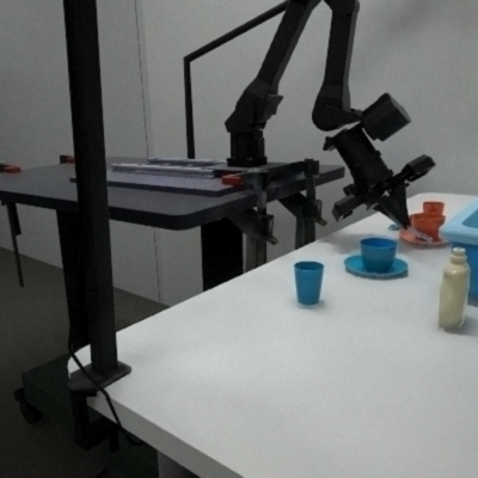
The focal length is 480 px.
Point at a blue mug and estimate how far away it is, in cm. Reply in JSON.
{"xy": [379, 259], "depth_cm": 76.0}
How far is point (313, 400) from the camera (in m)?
0.460
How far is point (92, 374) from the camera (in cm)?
51.7
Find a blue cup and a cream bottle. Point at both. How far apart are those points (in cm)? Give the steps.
Blue cup: at (311, 292), depth: about 66.2 cm
Cream bottle: at (451, 282), depth: about 57.2 cm
Difference across the image: about 14.4 cm
Depth difference = 66.2 - 57.2 = 9.0 cm
Distance = sqrt(difference across the image^2 + depth difference^2) = sqrt(14.4^2 + 9.0^2) = 17.0 cm
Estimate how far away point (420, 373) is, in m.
0.496
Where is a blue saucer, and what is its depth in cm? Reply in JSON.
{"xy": [350, 263], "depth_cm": 81.5}
